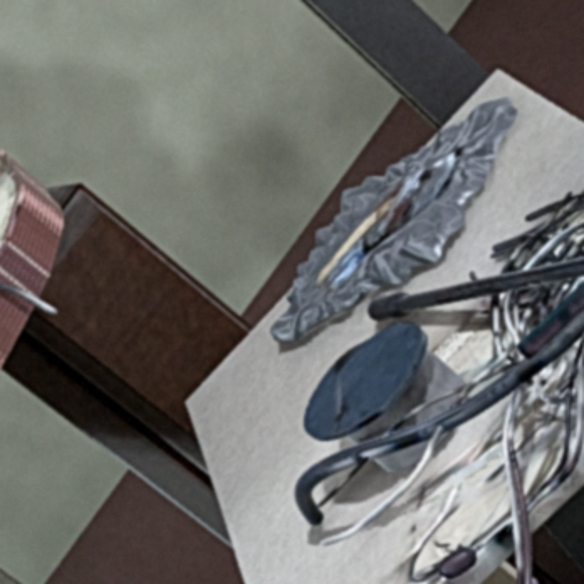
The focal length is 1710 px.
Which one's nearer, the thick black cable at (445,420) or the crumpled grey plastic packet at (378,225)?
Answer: The thick black cable
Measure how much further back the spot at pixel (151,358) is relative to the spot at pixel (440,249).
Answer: About 0.51 m
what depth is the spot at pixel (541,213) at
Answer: About 1.28 m
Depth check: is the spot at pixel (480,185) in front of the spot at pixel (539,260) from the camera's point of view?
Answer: No
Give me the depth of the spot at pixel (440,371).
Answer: About 1.18 m
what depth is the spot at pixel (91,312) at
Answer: About 1.85 m
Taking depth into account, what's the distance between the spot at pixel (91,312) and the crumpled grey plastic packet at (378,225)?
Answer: About 0.50 m
